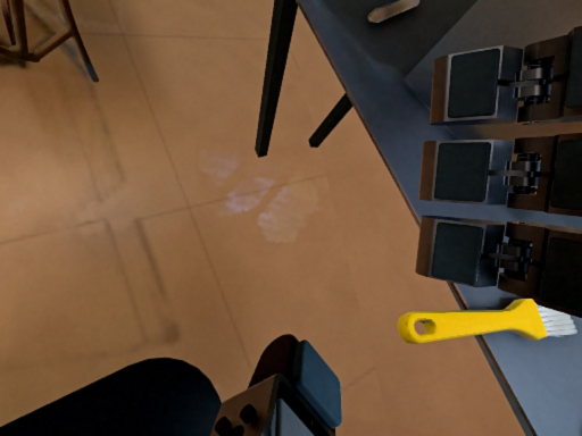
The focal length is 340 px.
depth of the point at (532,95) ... 11.8 cm
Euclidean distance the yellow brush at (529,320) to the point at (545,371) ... 3.3 cm
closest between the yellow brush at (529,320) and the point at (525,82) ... the point at (525,82)
